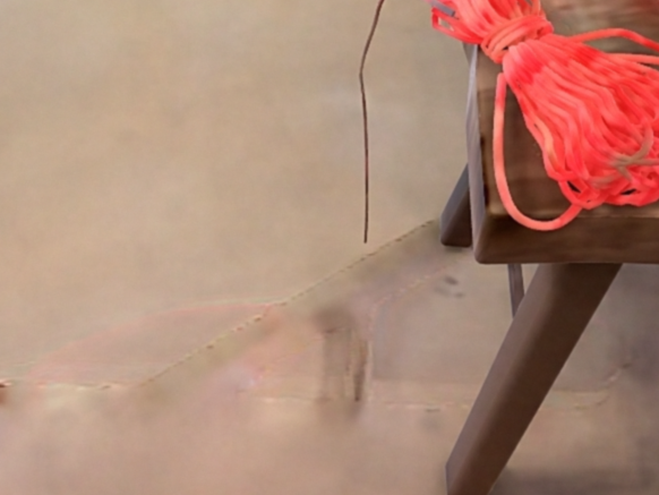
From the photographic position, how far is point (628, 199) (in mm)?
328

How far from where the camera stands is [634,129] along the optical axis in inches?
12.60

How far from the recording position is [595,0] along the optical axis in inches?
15.65

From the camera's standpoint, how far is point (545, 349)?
43.0 centimetres

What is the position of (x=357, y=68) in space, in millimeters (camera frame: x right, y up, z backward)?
(25, 167, -797)

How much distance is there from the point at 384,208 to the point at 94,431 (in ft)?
0.953

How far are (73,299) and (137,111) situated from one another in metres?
0.200

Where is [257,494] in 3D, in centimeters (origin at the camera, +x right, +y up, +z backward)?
(-4.9, -16.8, -57.4)

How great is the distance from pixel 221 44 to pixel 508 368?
48.8cm

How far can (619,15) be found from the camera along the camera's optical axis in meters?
0.392

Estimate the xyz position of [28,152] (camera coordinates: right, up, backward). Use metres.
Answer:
(-0.267, 0.084, -0.742)

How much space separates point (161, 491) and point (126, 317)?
14.2 centimetres

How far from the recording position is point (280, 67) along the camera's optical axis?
0.799m

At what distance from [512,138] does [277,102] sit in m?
0.446

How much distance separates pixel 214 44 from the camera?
0.816m

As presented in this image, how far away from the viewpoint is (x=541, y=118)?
352 millimetres

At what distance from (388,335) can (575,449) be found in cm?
15.3

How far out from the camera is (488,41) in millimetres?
374
